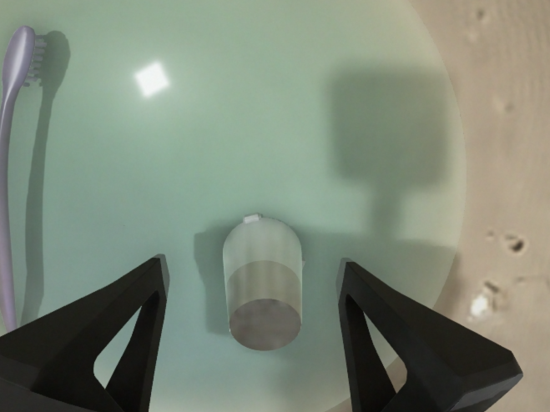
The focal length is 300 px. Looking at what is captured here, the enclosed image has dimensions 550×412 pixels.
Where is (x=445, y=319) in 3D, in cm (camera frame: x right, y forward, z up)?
(4.3, 6.3, -2.8)

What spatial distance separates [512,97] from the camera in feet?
0.244

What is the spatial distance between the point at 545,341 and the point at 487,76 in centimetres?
10.4

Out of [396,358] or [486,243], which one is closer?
[486,243]

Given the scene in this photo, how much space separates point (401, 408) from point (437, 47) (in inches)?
4.29

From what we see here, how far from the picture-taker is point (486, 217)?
3.85 inches

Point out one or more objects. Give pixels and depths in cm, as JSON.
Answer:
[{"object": "small cylinder", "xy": [266, 319], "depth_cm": 9.1}]

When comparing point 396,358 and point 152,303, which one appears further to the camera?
point 396,358

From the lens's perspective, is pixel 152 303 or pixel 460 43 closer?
pixel 460 43

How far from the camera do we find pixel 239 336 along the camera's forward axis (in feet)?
0.305

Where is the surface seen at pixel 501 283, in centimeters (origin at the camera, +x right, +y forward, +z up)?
(9.4, 9.7, -3.1)

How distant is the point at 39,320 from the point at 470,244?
0.478ft

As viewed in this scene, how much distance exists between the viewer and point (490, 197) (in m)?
0.095

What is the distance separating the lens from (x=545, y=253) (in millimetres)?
80

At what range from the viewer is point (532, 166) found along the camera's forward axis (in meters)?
0.078

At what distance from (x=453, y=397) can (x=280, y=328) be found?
2.40 inches

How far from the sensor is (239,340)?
0.307 ft

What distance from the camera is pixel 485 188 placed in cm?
9.5
